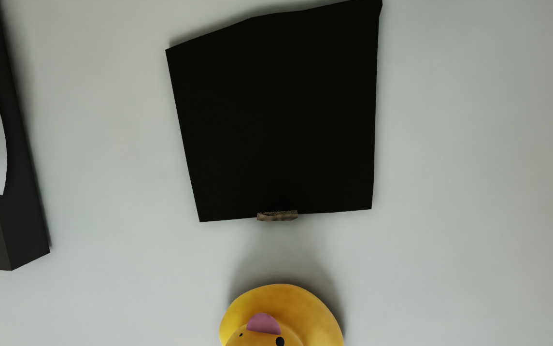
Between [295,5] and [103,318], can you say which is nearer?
[295,5]

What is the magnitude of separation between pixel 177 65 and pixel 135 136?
4.9 centimetres

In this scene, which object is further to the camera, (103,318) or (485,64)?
(103,318)

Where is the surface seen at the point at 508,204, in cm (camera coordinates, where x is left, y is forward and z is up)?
(-11.0, 14.6, -1.5)

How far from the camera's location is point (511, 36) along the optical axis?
134mm

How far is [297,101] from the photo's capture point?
15.3 cm

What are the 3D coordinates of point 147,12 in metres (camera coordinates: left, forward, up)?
(0.069, 0.165, 0.085)

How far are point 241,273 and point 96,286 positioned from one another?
106 millimetres

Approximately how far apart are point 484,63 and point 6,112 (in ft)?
0.84

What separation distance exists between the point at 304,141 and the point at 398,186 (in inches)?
2.05

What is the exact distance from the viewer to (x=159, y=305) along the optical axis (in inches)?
7.83

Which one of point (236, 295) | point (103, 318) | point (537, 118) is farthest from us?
point (103, 318)

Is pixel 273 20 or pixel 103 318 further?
pixel 103 318

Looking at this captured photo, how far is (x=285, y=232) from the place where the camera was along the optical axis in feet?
0.56

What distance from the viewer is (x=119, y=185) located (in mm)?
188

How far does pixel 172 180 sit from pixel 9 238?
104 millimetres

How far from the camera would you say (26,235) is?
0.19 metres

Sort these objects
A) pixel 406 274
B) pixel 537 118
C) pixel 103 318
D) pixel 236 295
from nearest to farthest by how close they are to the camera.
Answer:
pixel 537 118, pixel 406 274, pixel 236 295, pixel 103 318

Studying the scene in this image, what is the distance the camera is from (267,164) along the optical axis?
162mm

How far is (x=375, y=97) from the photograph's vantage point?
14.6cm

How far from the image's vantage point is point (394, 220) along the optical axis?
0.16m

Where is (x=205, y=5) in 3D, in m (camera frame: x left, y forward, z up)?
(0.036, 0.158, 0.085)

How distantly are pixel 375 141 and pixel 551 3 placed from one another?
0.09 m
